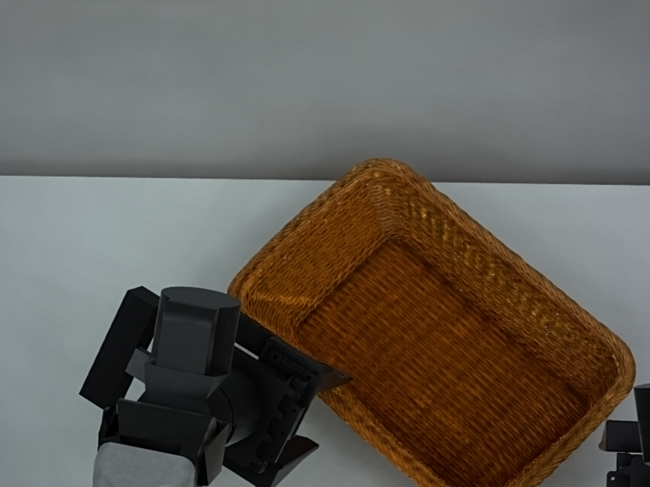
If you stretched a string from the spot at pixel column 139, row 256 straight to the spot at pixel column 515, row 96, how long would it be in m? 0.34 metres
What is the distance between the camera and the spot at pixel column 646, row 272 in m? 2.10 metres
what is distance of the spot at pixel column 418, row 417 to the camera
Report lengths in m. 2.03 metres
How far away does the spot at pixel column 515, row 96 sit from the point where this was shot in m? 2.08 metres
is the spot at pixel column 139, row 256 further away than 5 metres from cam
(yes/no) No
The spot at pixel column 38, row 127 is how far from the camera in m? 2.15 metres
